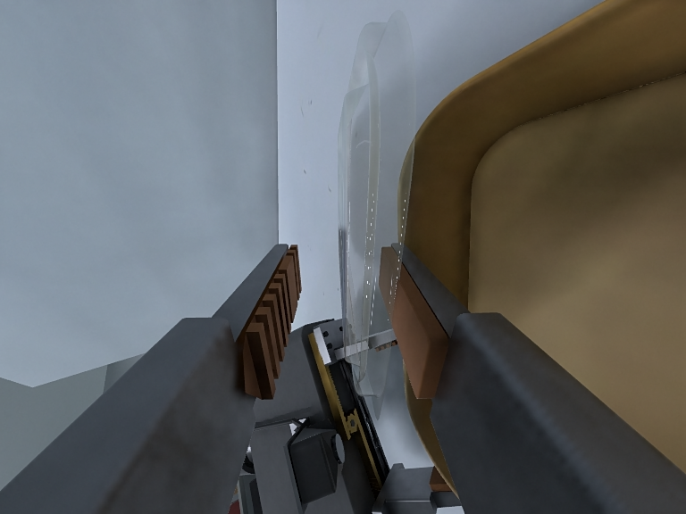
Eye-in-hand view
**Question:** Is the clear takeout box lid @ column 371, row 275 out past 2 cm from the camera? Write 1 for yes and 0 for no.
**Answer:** 1

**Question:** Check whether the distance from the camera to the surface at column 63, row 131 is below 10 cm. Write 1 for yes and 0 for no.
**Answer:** 0

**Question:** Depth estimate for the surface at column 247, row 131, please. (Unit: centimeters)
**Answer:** About 34.8 cm.

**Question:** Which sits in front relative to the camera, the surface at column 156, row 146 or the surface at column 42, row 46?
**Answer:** Looks like the surface at column 42, row 46.

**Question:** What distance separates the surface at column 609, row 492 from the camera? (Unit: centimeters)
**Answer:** Roughly 1.4 cm from the viewpoint.

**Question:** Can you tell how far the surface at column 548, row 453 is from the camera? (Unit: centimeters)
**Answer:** 1.7 cm, roughly.

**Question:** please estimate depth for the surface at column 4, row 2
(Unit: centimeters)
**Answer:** About 19.4 cm from the camera.

